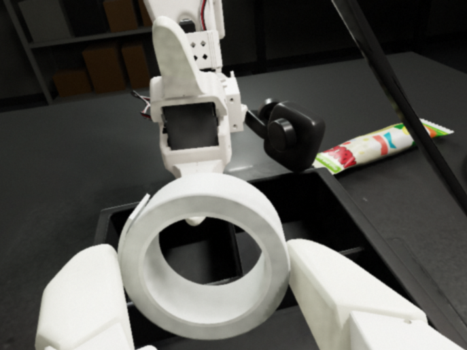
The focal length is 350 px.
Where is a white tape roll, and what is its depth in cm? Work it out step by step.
Location: (193, 309)
Endpoints: (183, 176), (222, 338)
Apparent size = √((222 − 183)² + (338 − 176)²) = 167 px
Real size ≈ 4.9 cm
Depth = focal length × real size ÷ apparent size = 350 × 4.9 ÷ 167 = 10.3 cm
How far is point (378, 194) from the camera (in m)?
0.307
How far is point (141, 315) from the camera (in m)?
0.192
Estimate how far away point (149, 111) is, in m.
0.526
